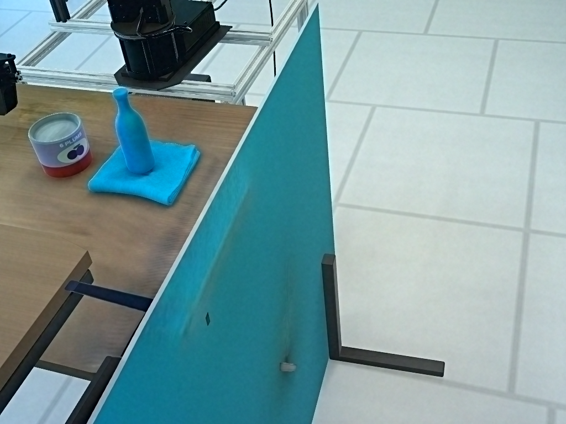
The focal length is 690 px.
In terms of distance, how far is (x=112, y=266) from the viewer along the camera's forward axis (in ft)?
2.42

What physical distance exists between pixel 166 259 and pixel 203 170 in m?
0.15

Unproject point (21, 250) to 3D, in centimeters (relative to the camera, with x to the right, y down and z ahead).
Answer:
(-22.0, 3.2, 57.6)

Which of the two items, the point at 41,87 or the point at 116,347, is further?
the point at 41,87

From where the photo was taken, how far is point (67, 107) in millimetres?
995

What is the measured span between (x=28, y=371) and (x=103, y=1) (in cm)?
110.1

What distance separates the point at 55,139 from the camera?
84.5cm

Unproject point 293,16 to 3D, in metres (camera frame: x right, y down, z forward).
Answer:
(0.020, -0.371, 1.302)

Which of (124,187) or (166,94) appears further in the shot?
(166,94)

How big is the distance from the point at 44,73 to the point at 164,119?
336 millimetres

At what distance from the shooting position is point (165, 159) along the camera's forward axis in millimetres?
856

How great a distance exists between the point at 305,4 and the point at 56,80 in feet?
1.67

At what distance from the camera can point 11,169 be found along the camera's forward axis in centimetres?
89.1

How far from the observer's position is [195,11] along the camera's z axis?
115.5cm

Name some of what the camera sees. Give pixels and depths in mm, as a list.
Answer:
- blue bottle (132,146): 805 mm
- folded blue cloth (171,157): 858 mm
- can (60,134): 852 mm

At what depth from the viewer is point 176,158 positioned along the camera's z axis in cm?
85.5

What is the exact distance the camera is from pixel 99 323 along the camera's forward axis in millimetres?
677
